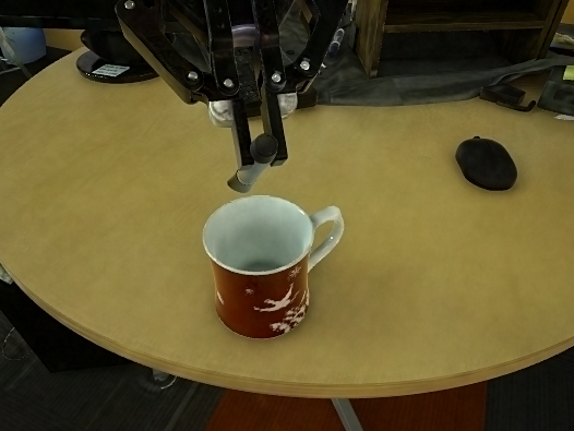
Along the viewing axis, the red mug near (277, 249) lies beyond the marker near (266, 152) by 20 cm.
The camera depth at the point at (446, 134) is 63 cm.
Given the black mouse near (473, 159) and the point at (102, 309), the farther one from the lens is the black mouse near (473, 159).
